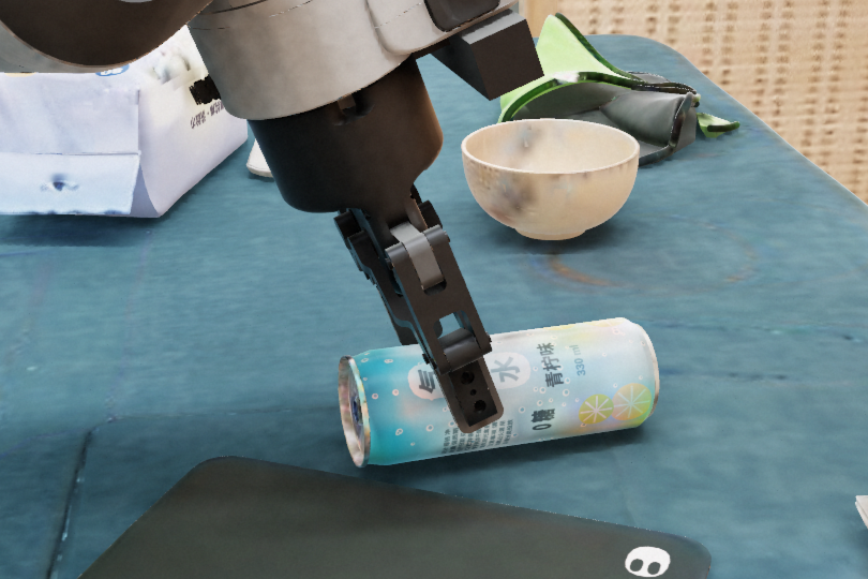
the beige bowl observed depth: 90.0cm
